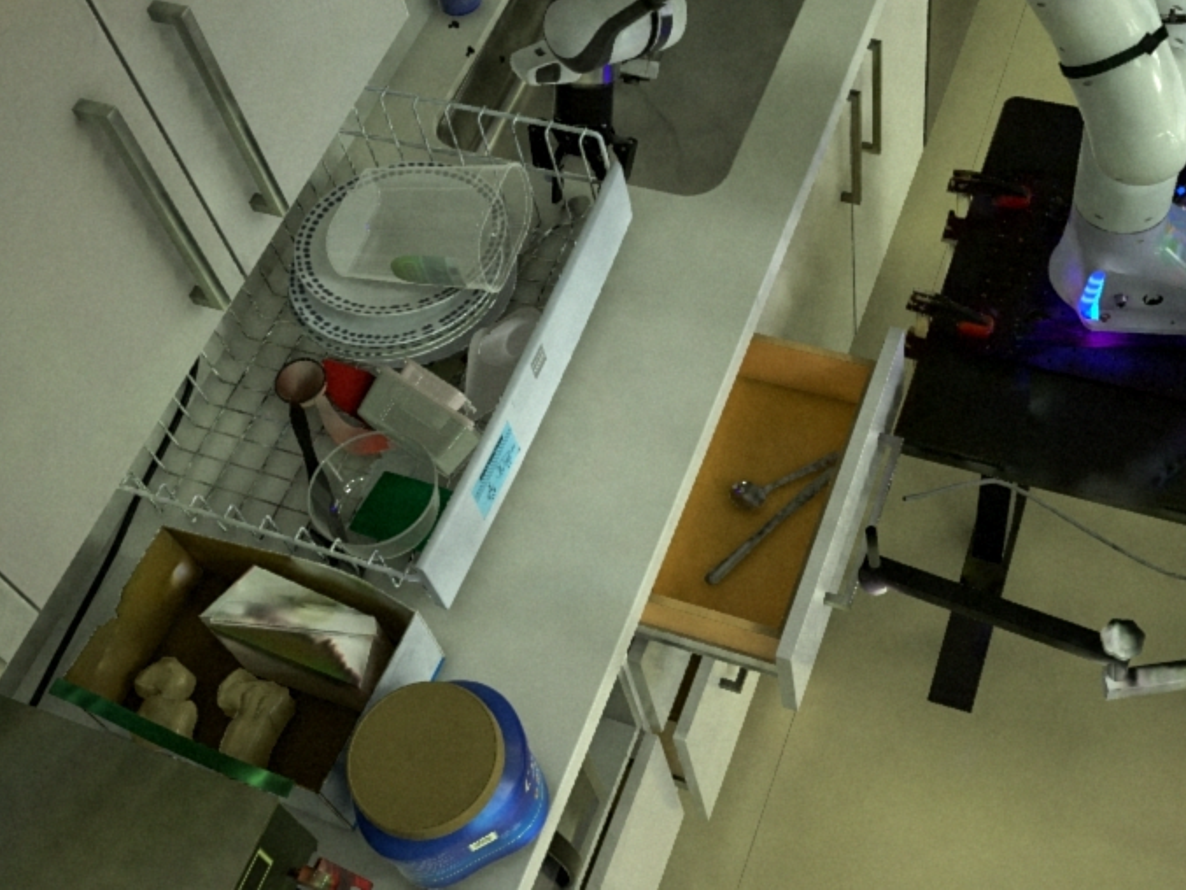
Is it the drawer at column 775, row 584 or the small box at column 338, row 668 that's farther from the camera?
the drawer
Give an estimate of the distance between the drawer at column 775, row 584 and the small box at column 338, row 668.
1.8 ft
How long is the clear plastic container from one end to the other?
0.7 ft
